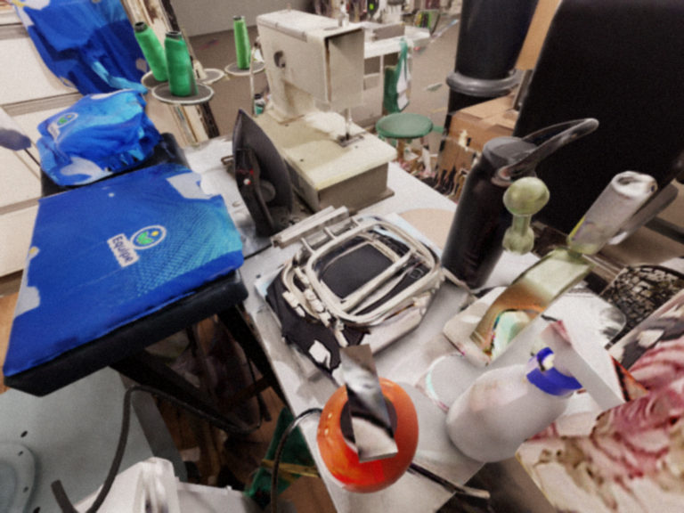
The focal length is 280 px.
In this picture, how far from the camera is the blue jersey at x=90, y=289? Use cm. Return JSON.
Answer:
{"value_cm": 40}
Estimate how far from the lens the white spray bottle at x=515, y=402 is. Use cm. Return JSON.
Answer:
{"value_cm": 21}
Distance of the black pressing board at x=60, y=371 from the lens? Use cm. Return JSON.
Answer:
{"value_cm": 36}
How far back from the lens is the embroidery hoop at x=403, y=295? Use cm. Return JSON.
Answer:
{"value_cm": 38}
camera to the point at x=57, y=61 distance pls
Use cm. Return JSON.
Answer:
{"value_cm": 103}
